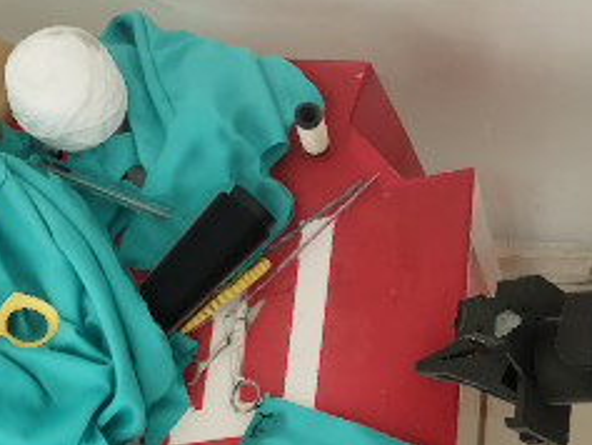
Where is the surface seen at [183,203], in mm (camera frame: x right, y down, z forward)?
(-79, -13, 1294)

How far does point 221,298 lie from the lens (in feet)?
4.206

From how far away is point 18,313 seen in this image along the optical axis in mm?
1240

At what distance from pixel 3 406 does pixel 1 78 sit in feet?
0.807

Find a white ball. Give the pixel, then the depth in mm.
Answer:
(81, 88), 1257 mm

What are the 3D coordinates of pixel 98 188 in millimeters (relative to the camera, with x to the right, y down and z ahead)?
(-140, -24, 1306)

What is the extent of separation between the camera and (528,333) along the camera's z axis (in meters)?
1.144

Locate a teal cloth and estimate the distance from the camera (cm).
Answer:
[173, 403], 126.9 cm

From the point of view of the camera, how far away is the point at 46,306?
4.052ft

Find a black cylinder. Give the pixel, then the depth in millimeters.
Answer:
(226, 228), 1253 millimeters

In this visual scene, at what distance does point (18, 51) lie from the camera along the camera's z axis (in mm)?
1270

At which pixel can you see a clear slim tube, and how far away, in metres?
[58, 168], 1.311 metres

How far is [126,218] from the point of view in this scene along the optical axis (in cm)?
131.7

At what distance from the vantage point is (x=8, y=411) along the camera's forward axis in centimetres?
120.9

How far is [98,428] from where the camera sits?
1226 mm
